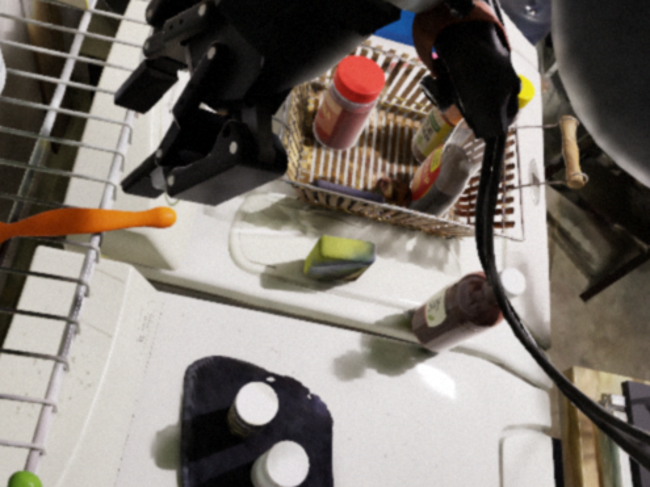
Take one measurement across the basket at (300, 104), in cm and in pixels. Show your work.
Physical size ≈ 24.2 cm
Edges: (363, 216), (405, 52)
Size in pixels = √((405 − 363)² + (216 − 52)²) = 169 px
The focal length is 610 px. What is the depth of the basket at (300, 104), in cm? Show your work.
Depth = focal length × physical size / size in pixels = 610 × 24.2 / 169 = 87.3 cm
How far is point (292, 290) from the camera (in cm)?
75.5
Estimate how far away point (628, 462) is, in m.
0.823
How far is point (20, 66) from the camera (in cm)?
120.3
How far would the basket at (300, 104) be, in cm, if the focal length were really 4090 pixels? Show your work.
Depth = focal length × physical size / size in pixels = 4090 × 24.2 / 169 = 585.7 cm
